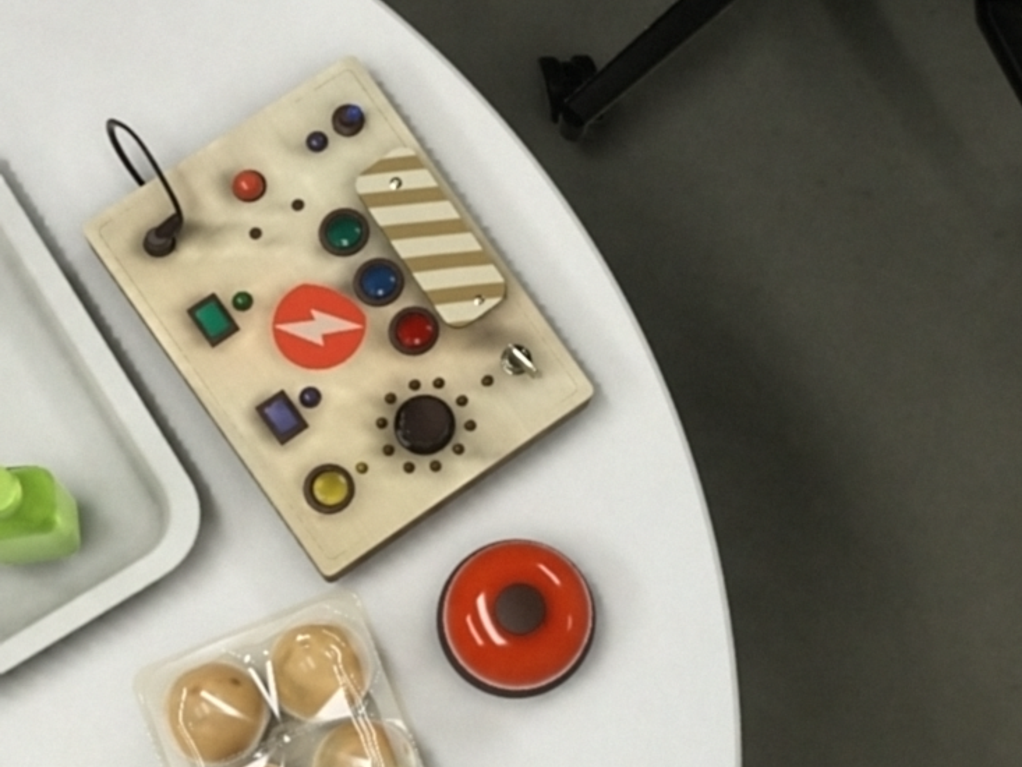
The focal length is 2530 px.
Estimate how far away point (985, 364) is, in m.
1.955
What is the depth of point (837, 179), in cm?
197.4
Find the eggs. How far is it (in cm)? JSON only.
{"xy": [233, 710], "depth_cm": 105.4}
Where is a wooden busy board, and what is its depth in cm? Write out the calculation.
Location: (361, 352)
Endpoints: (216, 138), (464, 492)
Size in the image = sqrt((464 - 216)^2 + (492 - 138)^2) = 432 px
Physical size ≈ 19.7 cm
Depth = focal length * physical size / size in the image = 2530 * 19.7 / 432 = 115.4 cm
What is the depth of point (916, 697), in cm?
189.2
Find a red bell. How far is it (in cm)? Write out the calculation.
Location: (544, 626)
Endpoints: (458, 676), (573, 562)
Size in the image = sqrt((573 - 458)^2 + (676 - 562)^2) = 162 px
Physical size ≈ 7.3 cm
Depth = focal length * physical size / size in the image = 2530 * 7.3 / 162 = 114.0 cm
